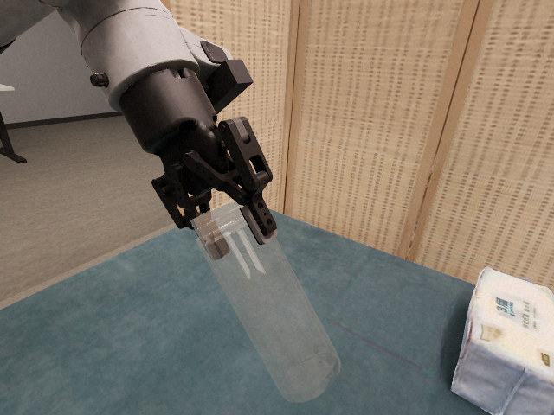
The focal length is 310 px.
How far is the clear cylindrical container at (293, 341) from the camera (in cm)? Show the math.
True span ≈ 18.9 cm
Opposite edges: (217, 206), (321, 394)
Span in the image = √((321 − 217)² + (394 − 206)²) = 215 px
Distance from the camera = focal length × true span ÷ span in the image = 310 × 18.9 ÷ 215 = 27.3 cm
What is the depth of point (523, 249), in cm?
85.5
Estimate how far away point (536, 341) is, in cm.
40.1
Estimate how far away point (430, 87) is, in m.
0.858
